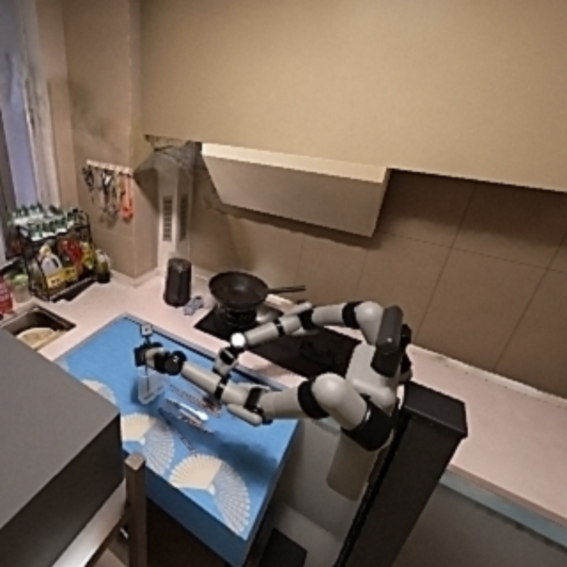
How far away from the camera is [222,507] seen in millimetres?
1074

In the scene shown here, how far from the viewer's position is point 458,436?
94.4 cm

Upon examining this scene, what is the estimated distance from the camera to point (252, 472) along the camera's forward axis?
3.922ft

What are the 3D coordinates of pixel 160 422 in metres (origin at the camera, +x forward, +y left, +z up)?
(1.233, 0.500, -0.496)

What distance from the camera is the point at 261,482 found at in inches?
46.31

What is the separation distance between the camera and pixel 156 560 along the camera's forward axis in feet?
5.034

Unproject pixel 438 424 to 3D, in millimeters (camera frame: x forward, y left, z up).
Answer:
(942, -303, -297)

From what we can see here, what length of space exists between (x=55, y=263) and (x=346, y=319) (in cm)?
147.4

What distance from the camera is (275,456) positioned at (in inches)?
49.98

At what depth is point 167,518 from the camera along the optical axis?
1679 millimetres

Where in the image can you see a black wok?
[227, 286]

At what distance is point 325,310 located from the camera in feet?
4.065
